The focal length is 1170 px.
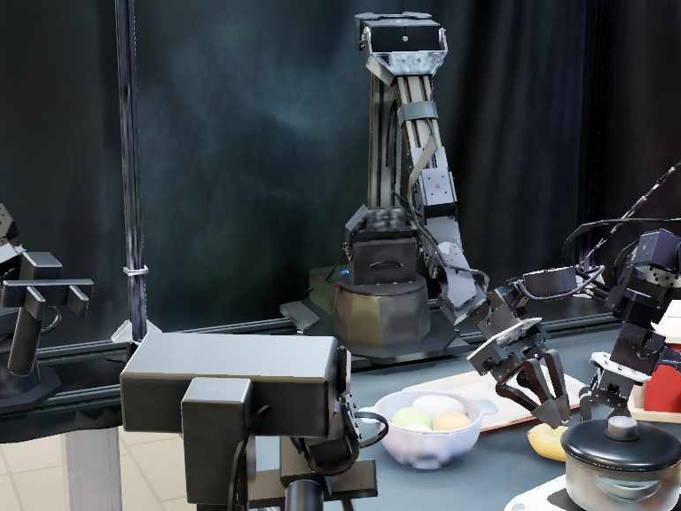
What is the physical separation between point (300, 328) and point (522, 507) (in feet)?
2.028

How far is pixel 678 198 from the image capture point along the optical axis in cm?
171.0

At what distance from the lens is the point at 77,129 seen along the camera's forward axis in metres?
1.576

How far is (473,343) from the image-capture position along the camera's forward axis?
1.660m

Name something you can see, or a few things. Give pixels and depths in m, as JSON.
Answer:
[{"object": "black lid", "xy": [646, 440], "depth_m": 1.114}]

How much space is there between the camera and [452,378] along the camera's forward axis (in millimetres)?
1513

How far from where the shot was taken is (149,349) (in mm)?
534

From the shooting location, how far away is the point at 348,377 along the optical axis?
54.5 cm

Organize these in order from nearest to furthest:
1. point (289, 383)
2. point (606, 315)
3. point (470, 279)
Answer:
point (289, 383), point (470, 279), point (606, 315)

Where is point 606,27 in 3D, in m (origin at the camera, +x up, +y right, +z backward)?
(0.348, 0.406, -1.791)

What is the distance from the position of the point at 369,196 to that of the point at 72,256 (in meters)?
0.421

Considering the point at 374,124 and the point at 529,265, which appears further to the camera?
the point at 529,265

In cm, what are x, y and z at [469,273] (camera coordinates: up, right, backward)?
(-2.1, 14.6, -132.7)

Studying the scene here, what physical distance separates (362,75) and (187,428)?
4.443 feet

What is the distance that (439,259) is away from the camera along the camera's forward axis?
1331 millimetres

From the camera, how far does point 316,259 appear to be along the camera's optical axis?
1.789 meters

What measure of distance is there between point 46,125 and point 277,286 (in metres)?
0.415

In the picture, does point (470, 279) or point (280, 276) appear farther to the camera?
point (280, 276)
